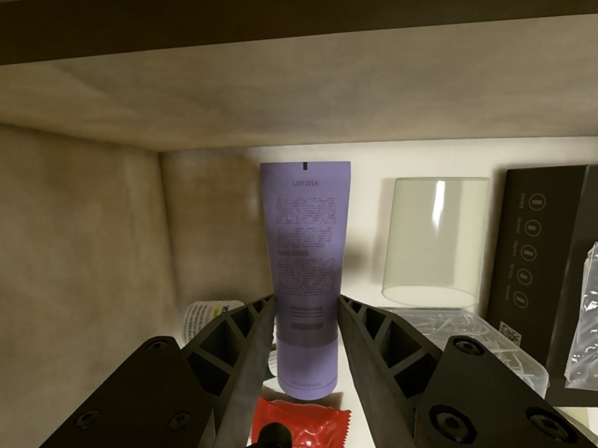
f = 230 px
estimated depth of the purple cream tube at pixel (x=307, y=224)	10.6cm
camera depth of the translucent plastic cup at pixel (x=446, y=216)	11.8cm
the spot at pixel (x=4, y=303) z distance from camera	6.9cm
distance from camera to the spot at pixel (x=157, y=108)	6.6cm
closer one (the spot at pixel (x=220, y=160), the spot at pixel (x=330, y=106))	The spot at pixel (x=330, y=106)
